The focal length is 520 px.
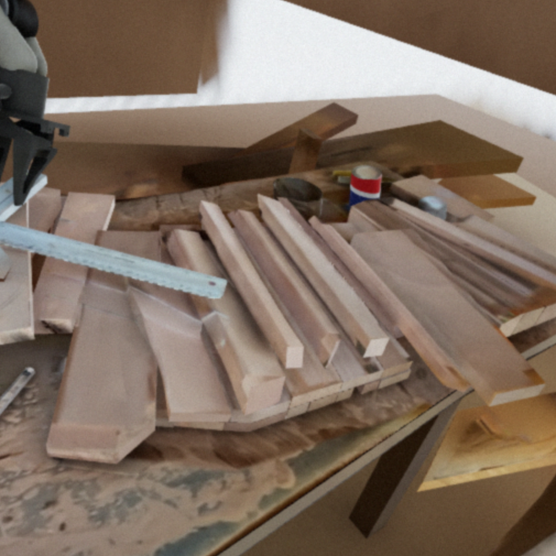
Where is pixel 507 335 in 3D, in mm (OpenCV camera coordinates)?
(330, 83, 766)

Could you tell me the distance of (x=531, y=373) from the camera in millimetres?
633

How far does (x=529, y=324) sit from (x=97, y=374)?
24.70 inches

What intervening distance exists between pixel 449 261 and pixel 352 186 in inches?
10.83

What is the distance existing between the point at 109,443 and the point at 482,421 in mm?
497

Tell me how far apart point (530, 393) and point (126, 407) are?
1.519ft

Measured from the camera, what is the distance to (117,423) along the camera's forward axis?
0.472 m

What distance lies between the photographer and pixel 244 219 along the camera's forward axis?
2.455 feet

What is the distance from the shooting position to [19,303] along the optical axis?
520 mm

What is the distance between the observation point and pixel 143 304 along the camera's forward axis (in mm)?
561

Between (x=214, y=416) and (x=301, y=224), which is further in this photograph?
(x=301, y=224)

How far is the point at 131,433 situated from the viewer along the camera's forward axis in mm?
467

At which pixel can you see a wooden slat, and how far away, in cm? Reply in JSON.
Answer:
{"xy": [203, 394], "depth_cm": 50.2}

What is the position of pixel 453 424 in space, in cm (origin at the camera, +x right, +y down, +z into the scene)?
(23.5, 19.8, 71.1)

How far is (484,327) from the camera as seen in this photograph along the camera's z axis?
27.01 inches

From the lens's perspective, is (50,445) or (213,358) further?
(213,358)

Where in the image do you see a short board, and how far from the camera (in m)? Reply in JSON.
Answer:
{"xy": [105, 333], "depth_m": 0.545}

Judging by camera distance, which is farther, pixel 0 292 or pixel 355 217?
pixel 355 217

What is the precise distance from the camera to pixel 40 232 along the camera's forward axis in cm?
55.5
